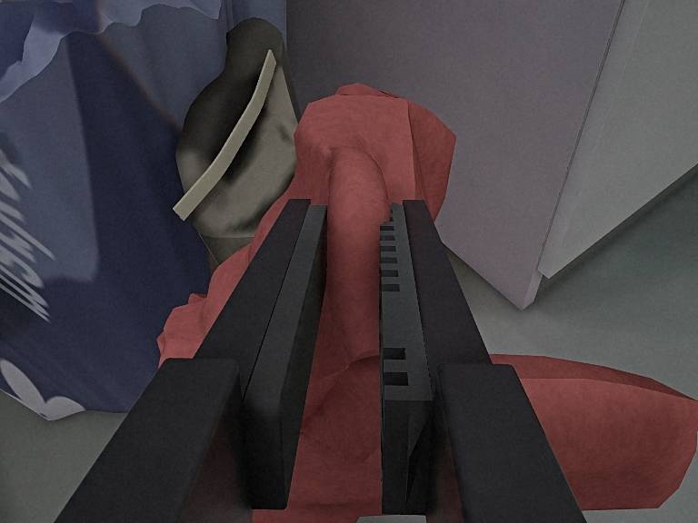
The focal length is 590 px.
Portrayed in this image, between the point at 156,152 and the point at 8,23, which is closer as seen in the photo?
the point at 8,23

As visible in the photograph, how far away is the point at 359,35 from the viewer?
1.838ft

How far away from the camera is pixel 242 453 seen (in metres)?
0.047

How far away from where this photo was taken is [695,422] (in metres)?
0.136

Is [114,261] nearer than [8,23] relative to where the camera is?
No

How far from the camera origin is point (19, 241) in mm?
329

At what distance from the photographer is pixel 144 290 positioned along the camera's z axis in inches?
15.90

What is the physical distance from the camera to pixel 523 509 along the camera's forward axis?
0.032m

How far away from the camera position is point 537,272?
0.542 meters

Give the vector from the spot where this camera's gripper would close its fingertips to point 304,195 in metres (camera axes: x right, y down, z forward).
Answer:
(-0.010, -0.009, 0.018)

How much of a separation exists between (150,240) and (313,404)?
305mm

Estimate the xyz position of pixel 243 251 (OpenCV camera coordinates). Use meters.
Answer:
(-0.028, -0.003, 0.159)

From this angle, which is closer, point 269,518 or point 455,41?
point 269,518

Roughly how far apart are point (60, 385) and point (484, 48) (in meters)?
0.439

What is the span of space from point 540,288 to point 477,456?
573 mm

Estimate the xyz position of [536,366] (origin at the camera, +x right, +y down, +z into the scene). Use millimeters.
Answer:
(39, 22, 122)

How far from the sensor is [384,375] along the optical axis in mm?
51

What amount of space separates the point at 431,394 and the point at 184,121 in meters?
0.356

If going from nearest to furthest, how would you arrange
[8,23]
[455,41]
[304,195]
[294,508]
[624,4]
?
[304,195] → [294,508] → [8,23] → [624,4] → [455,41]

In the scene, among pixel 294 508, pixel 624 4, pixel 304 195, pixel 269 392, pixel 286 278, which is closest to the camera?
pixel 269 392

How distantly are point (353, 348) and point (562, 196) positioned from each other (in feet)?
1.338

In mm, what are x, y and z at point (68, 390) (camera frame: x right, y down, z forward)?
(-243, 112, 516)

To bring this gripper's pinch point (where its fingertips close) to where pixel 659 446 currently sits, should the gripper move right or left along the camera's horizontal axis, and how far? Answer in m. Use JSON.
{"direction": "right", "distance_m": 0.065}

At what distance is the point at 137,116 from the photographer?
0.327 metres

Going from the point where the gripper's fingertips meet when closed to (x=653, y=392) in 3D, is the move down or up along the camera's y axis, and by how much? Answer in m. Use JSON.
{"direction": "down", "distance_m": 0.033}

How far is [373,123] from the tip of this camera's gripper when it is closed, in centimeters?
3.0

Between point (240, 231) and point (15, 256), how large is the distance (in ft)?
0.416
